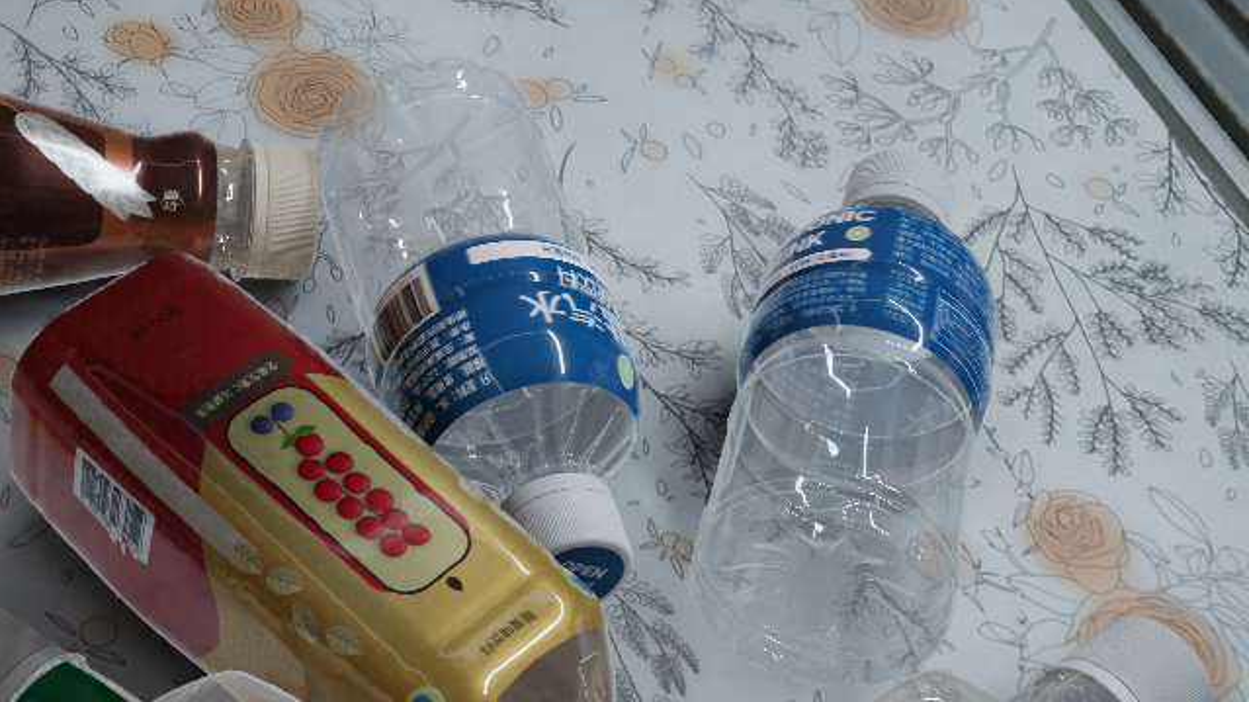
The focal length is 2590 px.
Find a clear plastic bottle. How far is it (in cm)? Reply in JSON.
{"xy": [814, 511], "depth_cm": 59.1}
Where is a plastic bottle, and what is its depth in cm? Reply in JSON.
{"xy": [382, 577], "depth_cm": 56.3}
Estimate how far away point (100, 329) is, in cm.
59.9
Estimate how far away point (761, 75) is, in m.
0.799
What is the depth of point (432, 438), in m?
0.623
